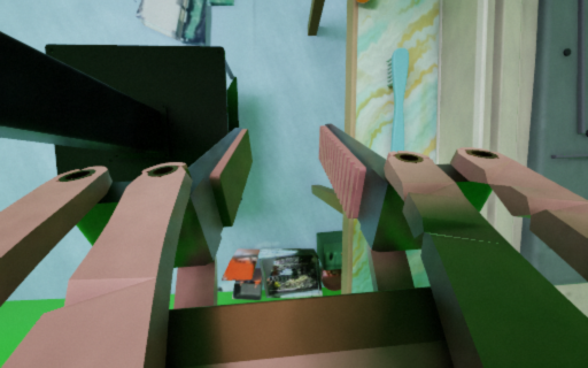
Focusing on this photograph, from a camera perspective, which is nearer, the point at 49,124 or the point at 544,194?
the point at 544,194

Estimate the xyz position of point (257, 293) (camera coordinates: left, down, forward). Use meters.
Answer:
(0.170, 0.516, 0.887)

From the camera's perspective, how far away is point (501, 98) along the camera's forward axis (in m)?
0.165

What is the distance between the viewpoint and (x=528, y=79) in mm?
169

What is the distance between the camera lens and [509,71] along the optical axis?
0.164 metres

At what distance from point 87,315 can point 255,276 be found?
3.400 feet

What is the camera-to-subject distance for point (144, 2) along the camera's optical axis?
863 mm

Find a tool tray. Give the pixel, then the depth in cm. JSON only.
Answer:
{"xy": [285, 273], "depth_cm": 91.8}

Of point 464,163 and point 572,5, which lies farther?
point 572,5

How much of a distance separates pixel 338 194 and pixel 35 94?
51.9 cm

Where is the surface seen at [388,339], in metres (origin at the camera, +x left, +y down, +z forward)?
(-0.009, 0.015, 0.018)

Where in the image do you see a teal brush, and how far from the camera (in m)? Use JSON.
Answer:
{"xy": [397, 132], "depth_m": 0.195}

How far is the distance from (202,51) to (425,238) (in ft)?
2.716

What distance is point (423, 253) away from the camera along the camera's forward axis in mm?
25

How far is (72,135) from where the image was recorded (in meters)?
0.366

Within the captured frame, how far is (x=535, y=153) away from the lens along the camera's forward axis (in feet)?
0.551

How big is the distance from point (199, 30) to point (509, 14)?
1.137 meters

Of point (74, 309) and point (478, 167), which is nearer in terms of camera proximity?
point (74, 309)

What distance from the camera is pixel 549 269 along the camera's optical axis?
0.168 m
